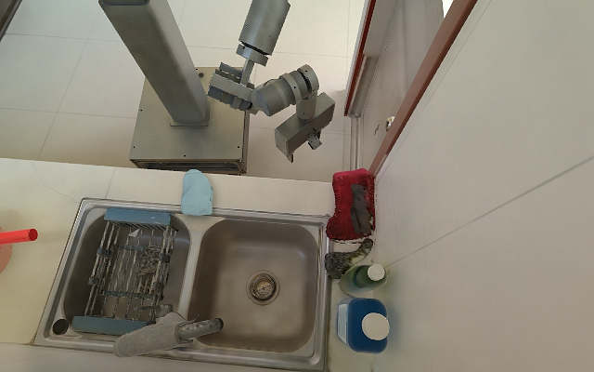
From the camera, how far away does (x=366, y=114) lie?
1806 millimetres

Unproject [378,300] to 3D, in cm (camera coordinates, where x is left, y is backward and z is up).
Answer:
(-17.0, -68.2, -24.0)

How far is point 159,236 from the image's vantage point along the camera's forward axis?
44.31 inches

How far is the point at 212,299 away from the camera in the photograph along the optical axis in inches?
40.80

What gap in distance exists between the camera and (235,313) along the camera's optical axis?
1.04 meters

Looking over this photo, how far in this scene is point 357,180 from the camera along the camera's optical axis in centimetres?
97.1

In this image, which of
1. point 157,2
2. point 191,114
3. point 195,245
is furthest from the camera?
point 191,114

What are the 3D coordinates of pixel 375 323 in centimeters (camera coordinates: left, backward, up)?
(-14.5, -60.3, -25.3)

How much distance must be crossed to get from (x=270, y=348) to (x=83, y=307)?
22.20 inches

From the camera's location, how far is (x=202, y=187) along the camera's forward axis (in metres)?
0.97

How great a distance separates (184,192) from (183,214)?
6.6 centimetres

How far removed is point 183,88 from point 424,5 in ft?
3.00

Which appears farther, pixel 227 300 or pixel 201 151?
pixel 201 151

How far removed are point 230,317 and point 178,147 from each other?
32.56 inches

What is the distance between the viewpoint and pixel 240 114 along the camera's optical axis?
156.8 cm

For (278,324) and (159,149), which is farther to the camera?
(159,149)

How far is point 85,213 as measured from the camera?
3.176 feet
